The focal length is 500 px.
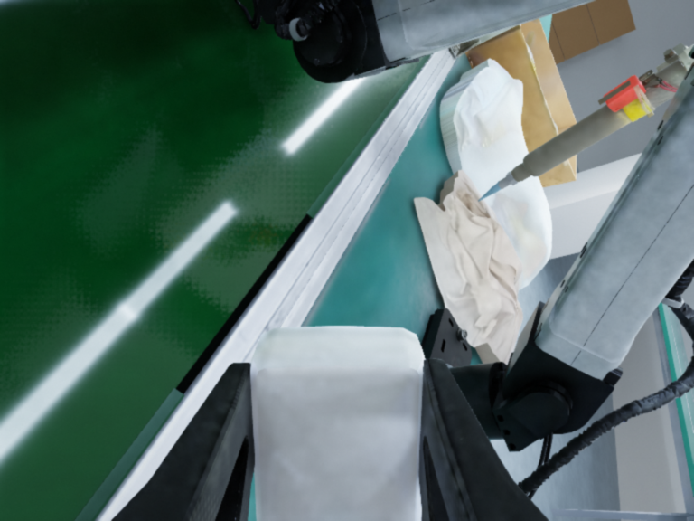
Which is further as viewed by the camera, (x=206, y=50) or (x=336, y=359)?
(x=206, y=50)

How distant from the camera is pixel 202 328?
28.4cm

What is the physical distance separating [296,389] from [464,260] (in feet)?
1.566

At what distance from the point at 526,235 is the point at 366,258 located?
39.2cm

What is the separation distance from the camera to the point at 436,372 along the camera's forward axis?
0.101m

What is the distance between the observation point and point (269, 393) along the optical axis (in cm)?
10.1

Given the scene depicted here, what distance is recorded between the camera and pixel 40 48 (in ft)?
0.807

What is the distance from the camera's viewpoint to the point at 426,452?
0.331 ft

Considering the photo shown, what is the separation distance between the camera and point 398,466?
0.345 ft

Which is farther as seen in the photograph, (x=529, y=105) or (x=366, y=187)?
(x=529, y=105)

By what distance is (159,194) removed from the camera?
11.12 inches

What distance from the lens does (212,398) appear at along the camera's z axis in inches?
3.72

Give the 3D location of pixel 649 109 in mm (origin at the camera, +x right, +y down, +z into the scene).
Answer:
(258, -128, 424)

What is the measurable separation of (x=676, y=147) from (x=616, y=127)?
189 mm

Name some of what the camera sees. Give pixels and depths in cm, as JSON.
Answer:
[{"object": "beige cloth rag", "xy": [482, 278], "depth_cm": 55.1}, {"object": "hanging dispenser", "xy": [636, 99], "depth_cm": 42.1}]

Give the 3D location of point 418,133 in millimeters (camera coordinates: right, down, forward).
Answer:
(87, -154, 601)

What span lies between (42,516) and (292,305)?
18.2cm

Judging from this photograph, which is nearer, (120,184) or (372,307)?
(120,184)
